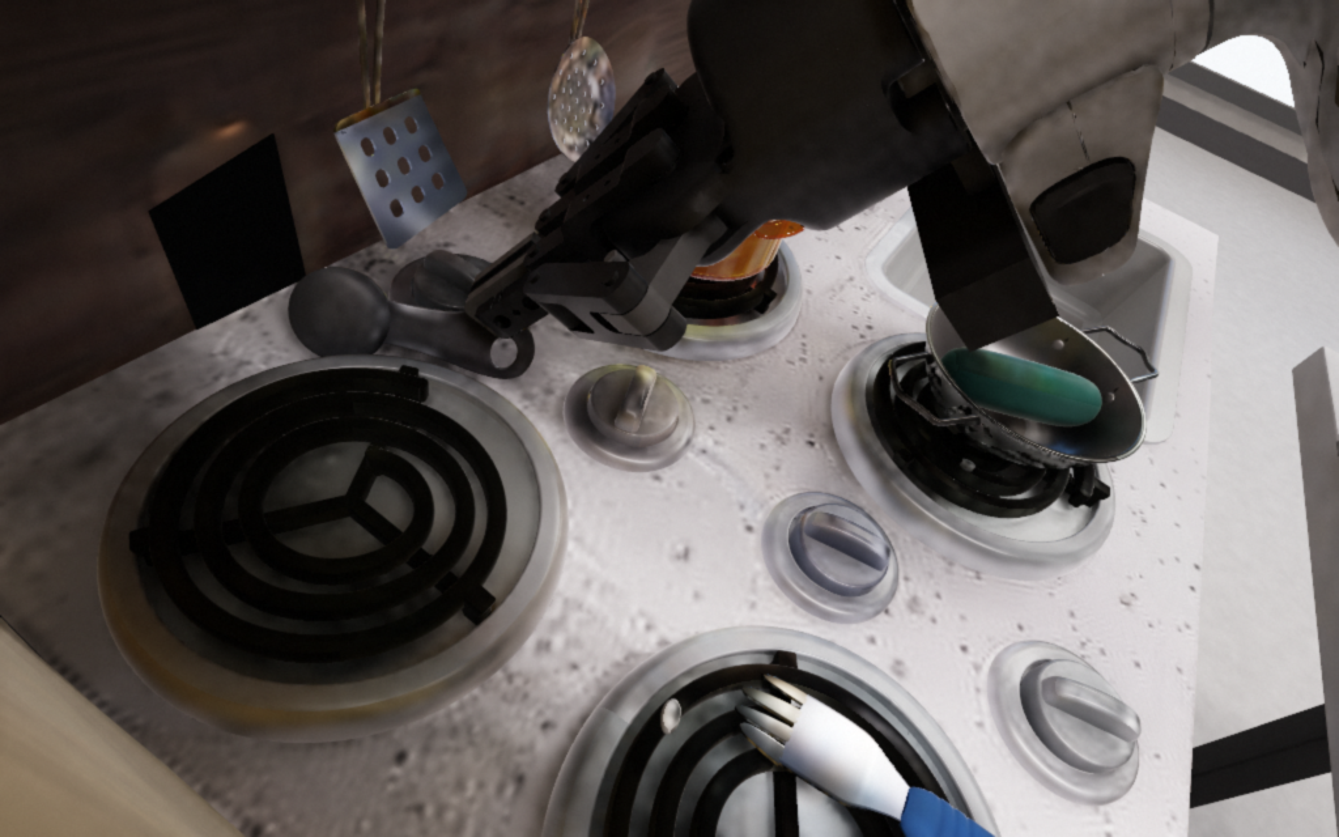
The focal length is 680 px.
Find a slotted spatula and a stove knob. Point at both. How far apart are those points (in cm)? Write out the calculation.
Slotted spatula: at (385, 220), depth ≈ 22.0 cm
Stove knob: at (863, 560), depth ≈ 24.8 cm
Offset in the image plane ≈ 19.9 cm
Depth offset = 24.8 - 22.0 = 2.8 cm
Distance = sqrt(offset in the image plane^2 + depth offset^2) = sqrt(19.9^2 + 2.8^2) = 20.1 cm
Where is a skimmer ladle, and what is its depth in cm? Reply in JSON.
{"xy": [576, 42], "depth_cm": 26.4}
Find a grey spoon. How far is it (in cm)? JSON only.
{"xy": [364, 322], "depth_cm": 25.7}
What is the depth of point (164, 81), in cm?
20.1
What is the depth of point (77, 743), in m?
0.06
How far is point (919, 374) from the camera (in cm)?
31.6
